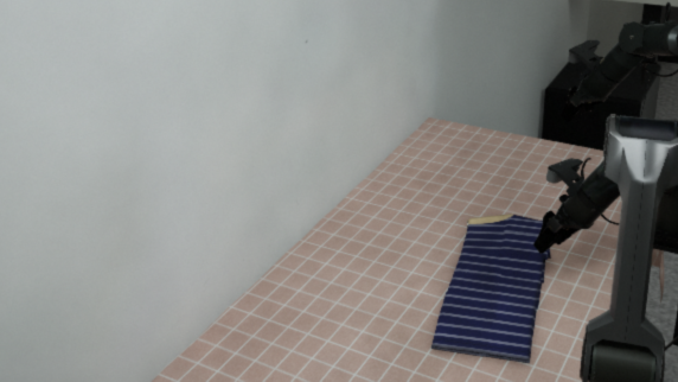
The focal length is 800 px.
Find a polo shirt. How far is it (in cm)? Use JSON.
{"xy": [499, 281], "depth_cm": 141.4}
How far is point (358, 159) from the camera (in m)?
1.763
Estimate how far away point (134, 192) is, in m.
1.129
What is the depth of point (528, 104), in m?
2.993
